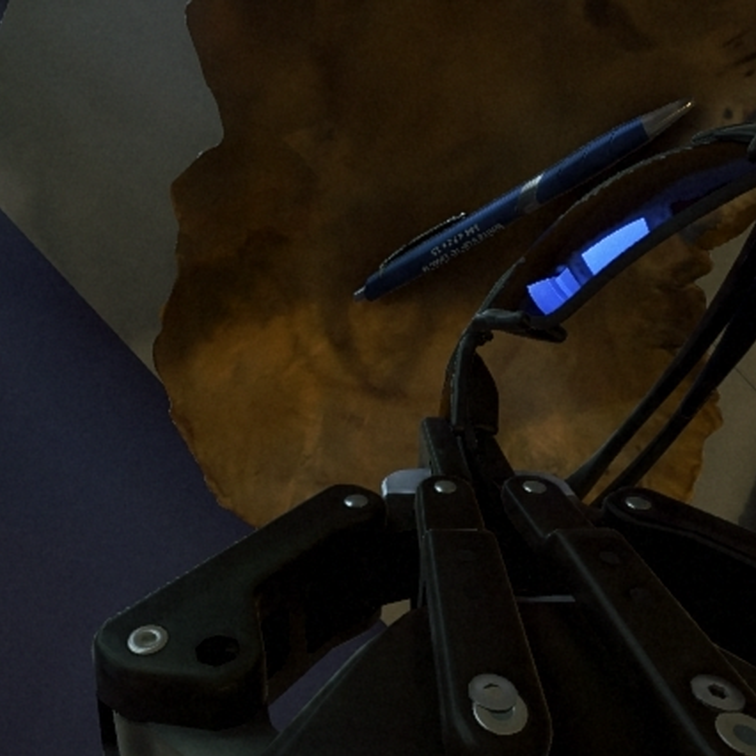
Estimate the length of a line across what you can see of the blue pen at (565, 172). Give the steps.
Physical size ≈ 13.9 cm
Opposite edges: (355, 293), (693, 99)
Size in the image = √((693 − 355)² + (293 − 99)²) = 390 px
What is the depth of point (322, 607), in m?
0.125
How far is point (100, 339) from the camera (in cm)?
40.2
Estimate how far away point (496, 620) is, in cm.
8.3
